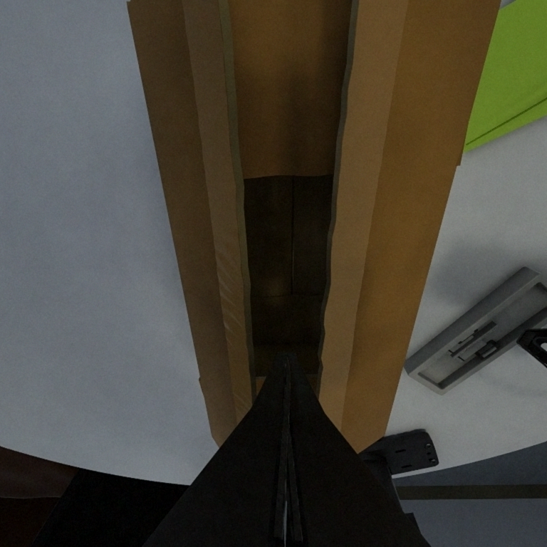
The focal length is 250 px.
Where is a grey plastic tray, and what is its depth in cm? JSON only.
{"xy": [488, 342], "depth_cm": 27.7}
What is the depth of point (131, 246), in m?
0.252
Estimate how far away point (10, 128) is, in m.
0.210
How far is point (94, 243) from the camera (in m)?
0.252
